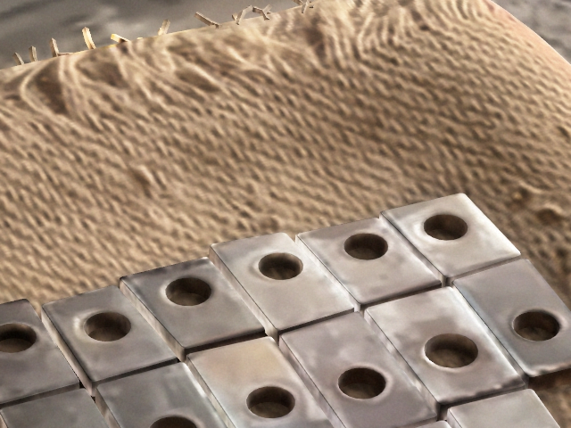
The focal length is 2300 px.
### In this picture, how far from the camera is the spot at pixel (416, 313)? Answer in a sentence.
The distance from the camera to the spot at pixel (416, 313) comes out to 587 millimetres.

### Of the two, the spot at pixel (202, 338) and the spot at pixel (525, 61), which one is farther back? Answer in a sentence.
Between the spot at pixel (525, 61) and the spot at pixel (202, 338), the one that lies farther from the camera is the spot at pixel (525, 61).

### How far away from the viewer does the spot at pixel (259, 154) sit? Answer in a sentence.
The distance between the lens and the spot at pixel (259, 154) is 644 millimetres.

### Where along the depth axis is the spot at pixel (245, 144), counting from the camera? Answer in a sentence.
In this image, the depth of the spot at pixel (245, 144) is roughly 646 millimetres.

